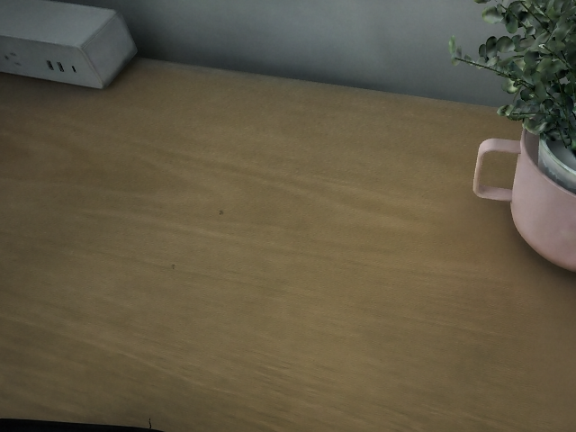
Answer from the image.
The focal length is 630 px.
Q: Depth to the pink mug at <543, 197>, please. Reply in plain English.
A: That's 44.3 cm.
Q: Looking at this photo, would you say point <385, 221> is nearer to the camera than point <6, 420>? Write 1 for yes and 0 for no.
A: 0
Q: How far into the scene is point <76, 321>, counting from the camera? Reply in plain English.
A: Approximately 48.6 cm.
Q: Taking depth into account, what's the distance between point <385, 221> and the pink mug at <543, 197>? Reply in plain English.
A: I'd say 13.4 cm.
